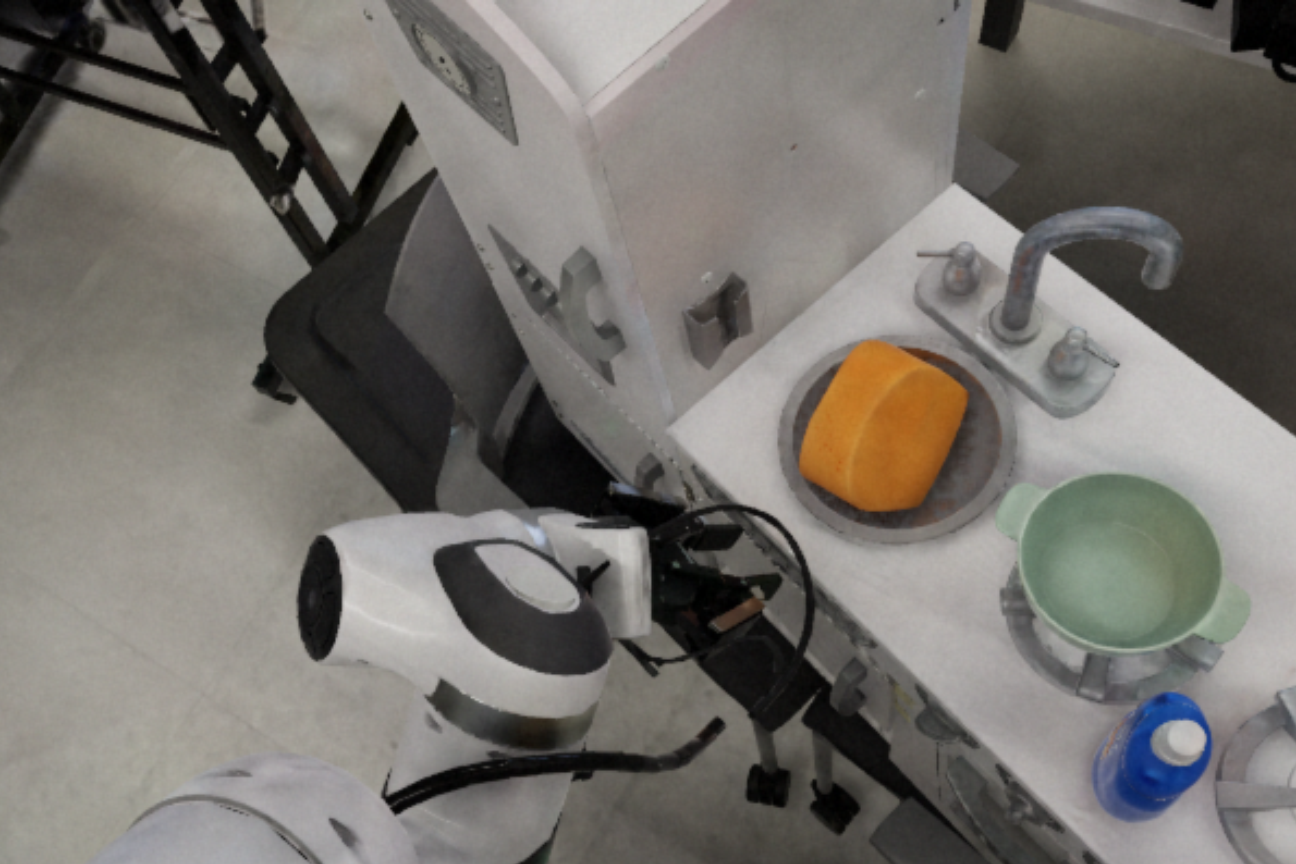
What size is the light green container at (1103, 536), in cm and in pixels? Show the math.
Actual size ≈ 12.0 cm
Edge pixels: (1019, 578), (1221, 547)
Size in pixels = sqrt((1221 - 1019)^2 + (578 - 547)^2) = 204 px
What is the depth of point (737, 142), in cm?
81.1
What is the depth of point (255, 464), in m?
2.12
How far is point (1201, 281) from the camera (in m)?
1.90
